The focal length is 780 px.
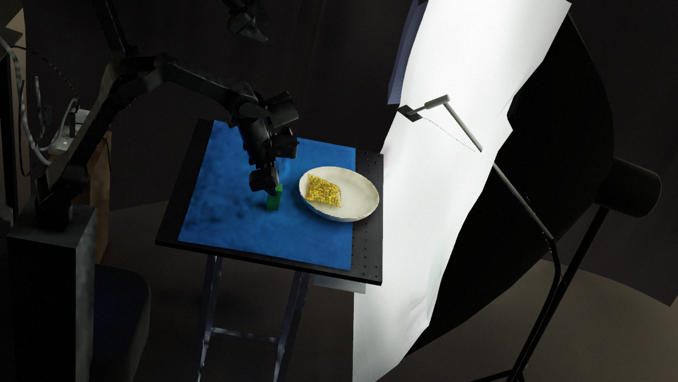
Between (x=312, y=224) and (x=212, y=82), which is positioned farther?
(x=312, y=224)

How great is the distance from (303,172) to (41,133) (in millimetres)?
690

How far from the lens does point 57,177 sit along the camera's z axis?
1.548 m

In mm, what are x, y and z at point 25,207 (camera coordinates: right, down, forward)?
(-670, 36, 1660)

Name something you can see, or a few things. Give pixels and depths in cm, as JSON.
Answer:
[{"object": "cord", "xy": [18, 74], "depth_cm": 212.3}]

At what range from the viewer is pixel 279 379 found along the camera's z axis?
208.4 cm

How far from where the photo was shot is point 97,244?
250.2 cm

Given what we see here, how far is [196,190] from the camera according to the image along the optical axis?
5.956 feet

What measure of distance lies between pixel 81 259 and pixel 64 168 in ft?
0.740

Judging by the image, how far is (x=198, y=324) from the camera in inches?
77.58

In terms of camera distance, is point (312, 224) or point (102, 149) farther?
point (102, 149)

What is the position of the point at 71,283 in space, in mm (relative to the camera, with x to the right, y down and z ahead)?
(-569, 197, 1656)

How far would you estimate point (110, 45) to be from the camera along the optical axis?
1.928m

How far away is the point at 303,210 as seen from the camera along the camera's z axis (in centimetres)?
184.0

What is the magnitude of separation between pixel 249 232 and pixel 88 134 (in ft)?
1.358

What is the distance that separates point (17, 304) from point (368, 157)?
3.056 ft

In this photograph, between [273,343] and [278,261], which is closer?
[278,261]

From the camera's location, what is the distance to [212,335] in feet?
7.880
